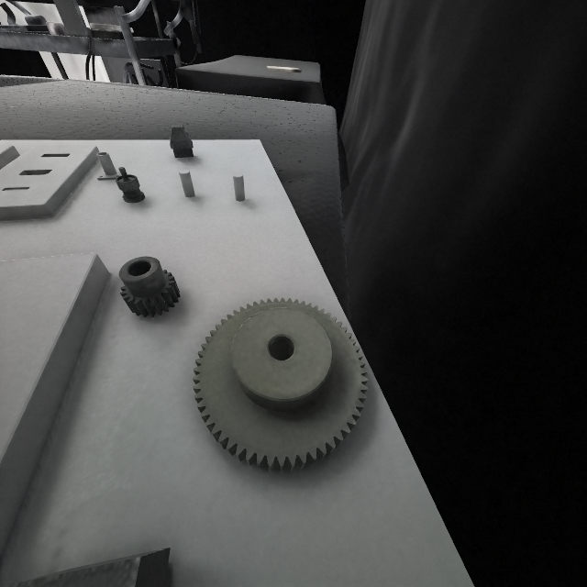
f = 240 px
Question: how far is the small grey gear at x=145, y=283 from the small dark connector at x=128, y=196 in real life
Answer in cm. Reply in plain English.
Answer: ~11.5cm

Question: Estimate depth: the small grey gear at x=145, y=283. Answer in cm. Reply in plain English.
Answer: 10.0cm or so.

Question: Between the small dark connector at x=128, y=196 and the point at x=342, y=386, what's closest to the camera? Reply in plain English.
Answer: The point at x=342, y=386 is nearer.

